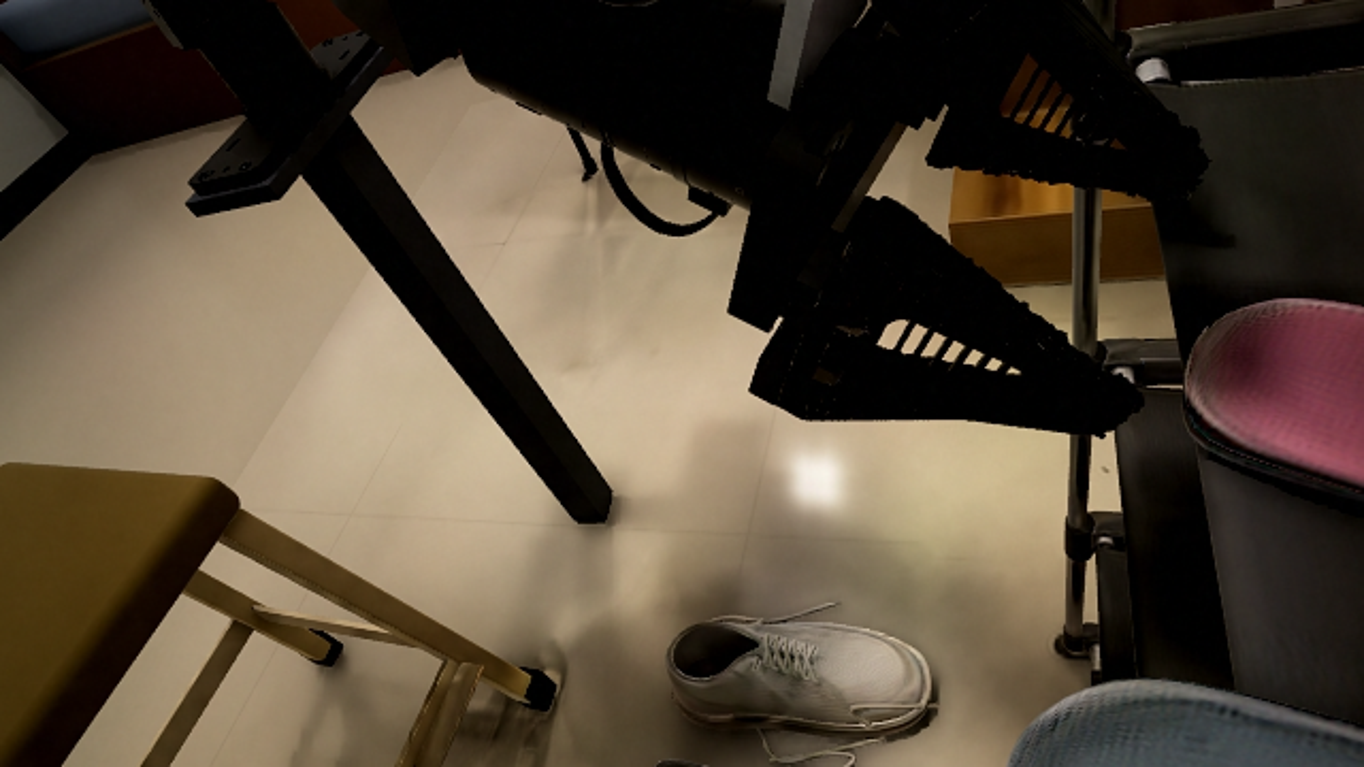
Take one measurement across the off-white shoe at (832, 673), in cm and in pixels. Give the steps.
True span ≈ 23.5 cm
Endpoints: (678, 706), (922, 654)
Span in pixels = sqrt((922 - 678)^2 + (706 - 654)^2) = 249 px
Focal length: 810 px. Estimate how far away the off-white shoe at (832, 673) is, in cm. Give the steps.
Depth = focal length * true span / span in pixels = 810 * 23.5 / 249 = 76.4 cm
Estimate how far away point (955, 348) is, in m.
0.982
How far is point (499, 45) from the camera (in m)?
0.232
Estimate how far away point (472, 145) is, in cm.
181.0
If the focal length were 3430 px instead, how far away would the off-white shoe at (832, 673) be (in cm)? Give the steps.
Depth = focal length * true span / span in pixels = 3430 * 23.5 / 249 = 323.7 cm
